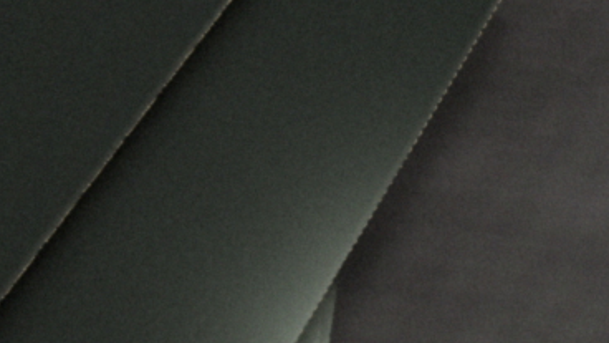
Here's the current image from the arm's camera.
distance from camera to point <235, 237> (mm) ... 170
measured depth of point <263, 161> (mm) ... 175
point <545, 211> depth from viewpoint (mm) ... 291
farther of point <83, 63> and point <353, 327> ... point <353, 327>
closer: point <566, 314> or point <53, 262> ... point <53, 262>
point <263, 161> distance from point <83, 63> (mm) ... 28
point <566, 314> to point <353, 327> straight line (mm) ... 44
